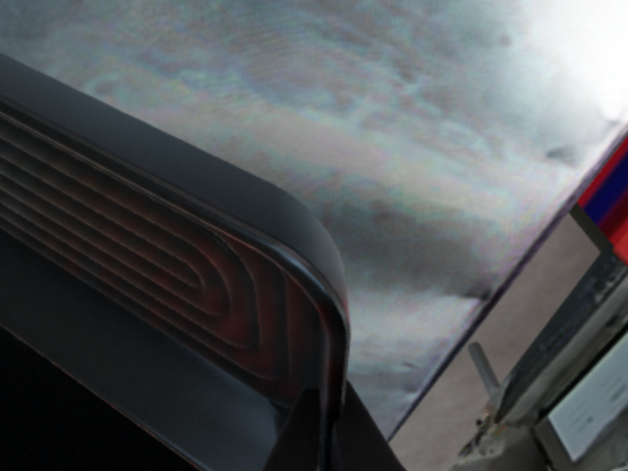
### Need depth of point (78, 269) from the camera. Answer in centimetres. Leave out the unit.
17.0

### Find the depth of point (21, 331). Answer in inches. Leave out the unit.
7.0

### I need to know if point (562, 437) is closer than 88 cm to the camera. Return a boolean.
false

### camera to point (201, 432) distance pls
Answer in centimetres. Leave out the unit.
15.5

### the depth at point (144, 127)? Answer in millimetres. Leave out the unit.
102

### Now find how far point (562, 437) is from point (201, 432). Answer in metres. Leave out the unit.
1.403

